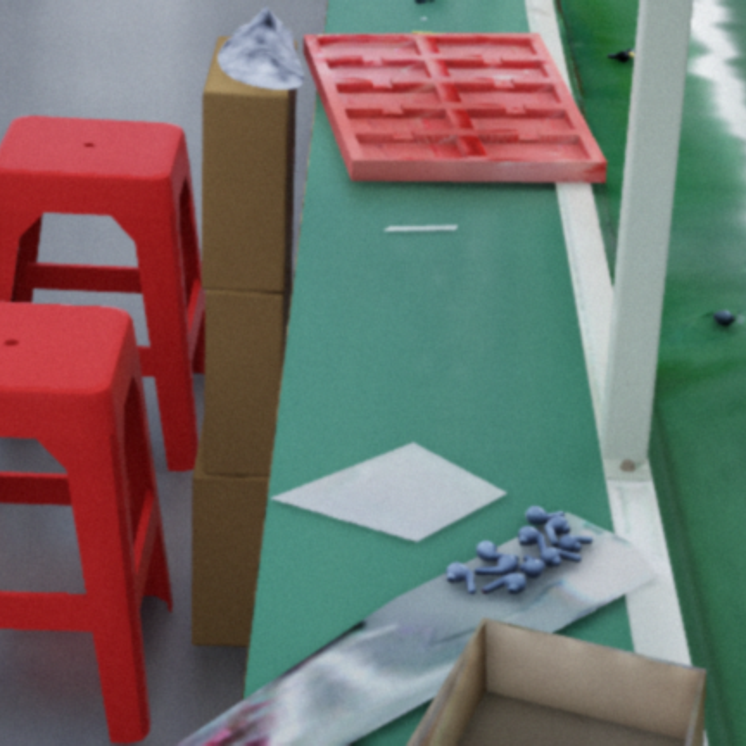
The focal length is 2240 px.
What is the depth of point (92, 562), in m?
2.764
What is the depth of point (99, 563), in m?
2.766
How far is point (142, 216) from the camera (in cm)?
338.6
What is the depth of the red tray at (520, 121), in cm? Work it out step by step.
True size ≈ 31.3 cm
Opposite edges: (324, 107), (578, 107)
Apparent size = 578 - 324 = 254 px
Depth = focal length × true size / apparent size = 2240 × 31.3 / 254 = 276.0 cm
